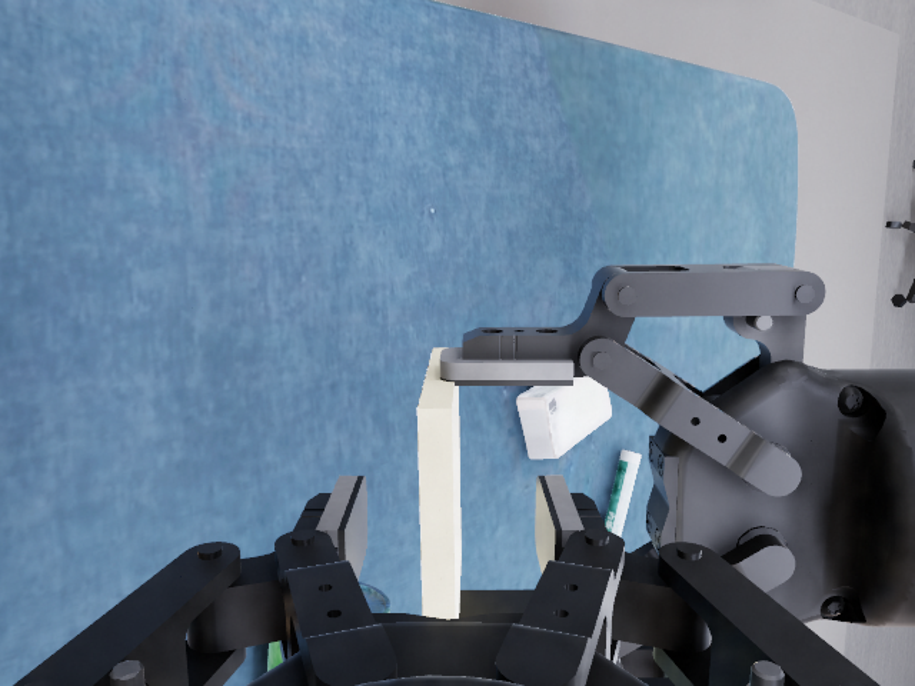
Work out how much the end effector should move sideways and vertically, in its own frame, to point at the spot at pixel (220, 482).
Go 124 millimeters to the left and 70 millimeters down.

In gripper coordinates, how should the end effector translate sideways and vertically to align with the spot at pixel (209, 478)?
The sideways and vertical offset from the gripper's axis to the spot at pixel (209, 478) is 129 millimeters to the left and 66 millimeters down.

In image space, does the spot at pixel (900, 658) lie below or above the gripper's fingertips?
In the picture, the spot at pixel (900, 658) is below the gripper's fingertips.

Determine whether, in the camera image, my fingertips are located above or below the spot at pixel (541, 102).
In the camera image, the fingertips are below the spot at pixel (541, 102).

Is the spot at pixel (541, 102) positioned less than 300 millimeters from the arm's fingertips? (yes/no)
No.

